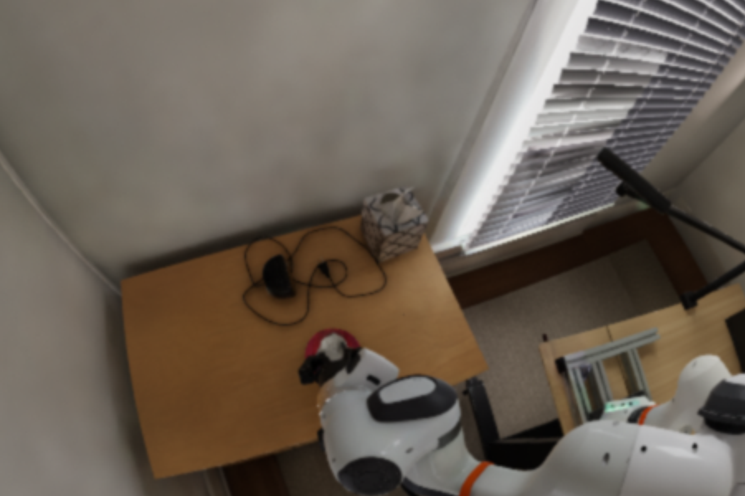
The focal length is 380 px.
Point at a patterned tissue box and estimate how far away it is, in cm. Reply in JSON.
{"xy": [398, 225], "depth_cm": 82.6}
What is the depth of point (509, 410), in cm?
151.3
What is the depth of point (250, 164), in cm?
71.0
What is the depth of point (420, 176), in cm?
99.9
